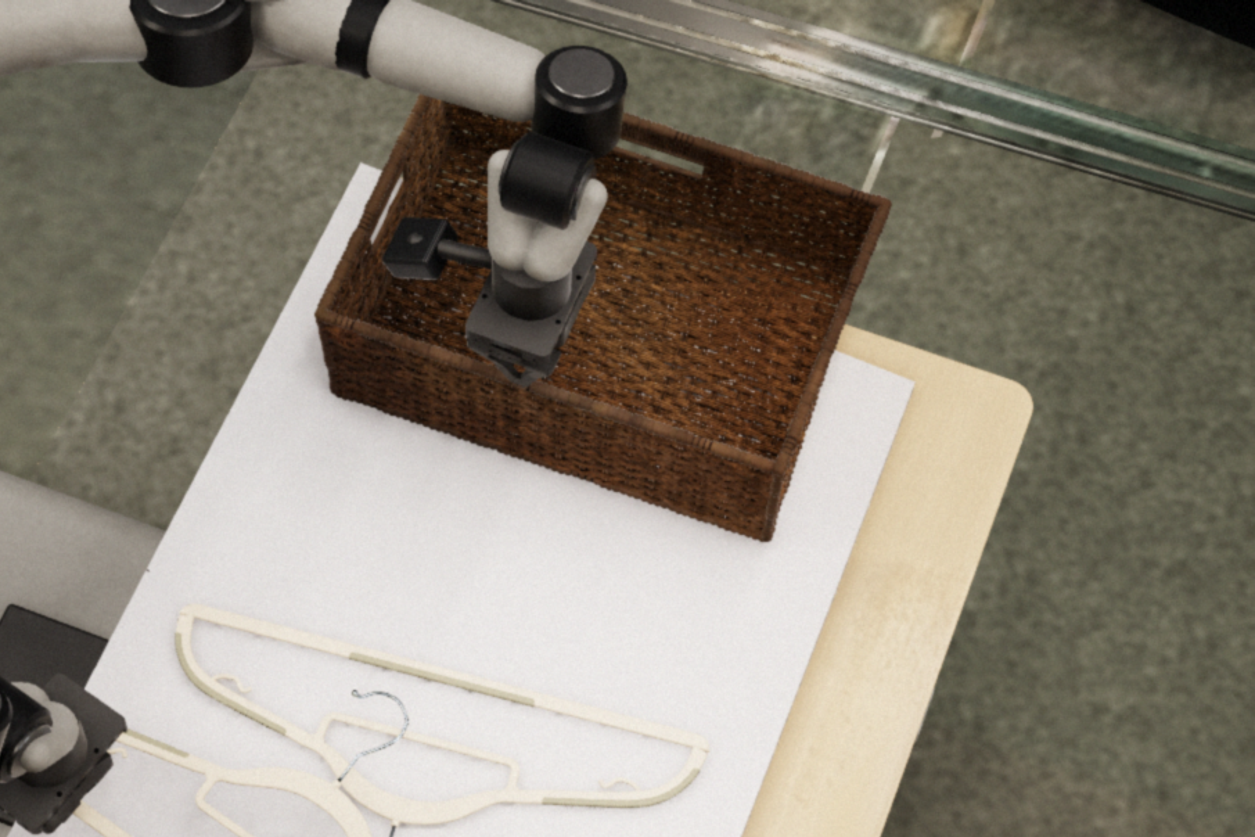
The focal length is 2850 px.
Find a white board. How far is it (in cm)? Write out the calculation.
Position in the image: (650, 600)
Edges: (206, 456), (799, 690)
Apparent size = sqrt((799 - 206)**2 + (690 - 456)**2) = 637 px
Real size ~ 50.6 cm
Depth = focal length * real size / apparent size = 2850 * 50.6 / 637 = 226.4 cm
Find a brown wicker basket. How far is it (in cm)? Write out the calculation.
Position in the image: (482, 419)
Edges: (533, 464), (651, 119)
Apparent size = sqrt((651 - 533)**2 + (464 - 119)**2) = 365 px
Real size ~ 29.1 cm
Depth = focal length * real size / apparent size = 2850 * 29.1 / 365 = 227.2 cm
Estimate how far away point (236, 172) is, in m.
3.172
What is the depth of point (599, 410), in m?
2.151
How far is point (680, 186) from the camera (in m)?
2.332
